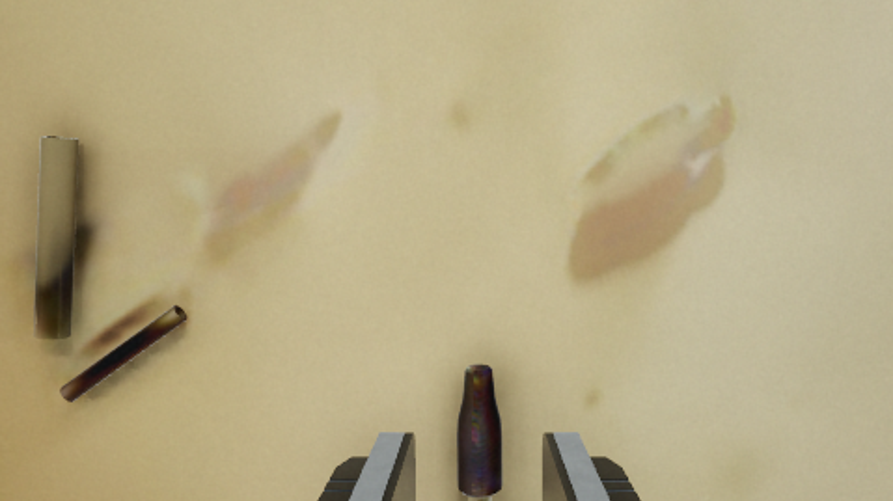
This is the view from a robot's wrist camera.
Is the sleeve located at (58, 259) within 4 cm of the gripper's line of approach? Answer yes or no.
no

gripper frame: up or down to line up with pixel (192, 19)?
up

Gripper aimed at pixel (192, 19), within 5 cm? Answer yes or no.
no

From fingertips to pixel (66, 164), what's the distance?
10.7 cm

